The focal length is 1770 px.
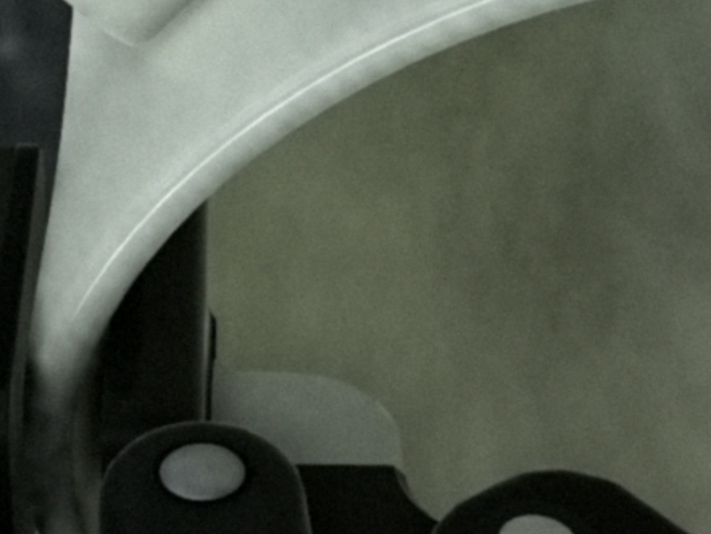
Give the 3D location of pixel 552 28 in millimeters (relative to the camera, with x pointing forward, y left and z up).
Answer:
(209, -23, 28)

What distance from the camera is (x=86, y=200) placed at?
0.373 ft

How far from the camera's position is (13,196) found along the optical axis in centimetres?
13.2

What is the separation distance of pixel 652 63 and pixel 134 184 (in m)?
0.103

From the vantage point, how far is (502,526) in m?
0.100

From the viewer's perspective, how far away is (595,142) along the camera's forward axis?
0.651 feet

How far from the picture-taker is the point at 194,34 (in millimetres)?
111

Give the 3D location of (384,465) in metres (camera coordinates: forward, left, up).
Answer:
(0.113, -0.002, -0.012)

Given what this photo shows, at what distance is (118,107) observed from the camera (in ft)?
0.381

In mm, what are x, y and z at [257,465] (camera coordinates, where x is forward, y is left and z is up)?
(103, 6, -11)

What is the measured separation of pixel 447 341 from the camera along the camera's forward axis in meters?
0.187

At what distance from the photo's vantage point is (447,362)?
0.607 feet

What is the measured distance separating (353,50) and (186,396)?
27 mm

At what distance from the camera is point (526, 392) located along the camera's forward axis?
18.4 cm
